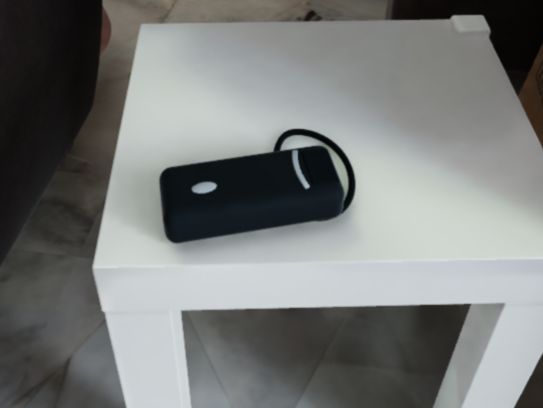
The segment joining the spot at pixel (389, 379) and the black portable speaker near (281, 180) has a length of 41 cm.
Measured from the camera, the closer of the spot at pixel (492, 292) and the spot at pixel (389, 379) is the spot at pixel (492, 292).
The black portable speaker near (281, 180) appears at a camera distance of 46 cm.
The spot at pixel (101, 179) and the spot at pixel (144, 16) differ in depth, and the closer of them is the spot at pixel (101, 179).
The z-distance from the camera to the spot at pixel (297, 374) is 79 cm.
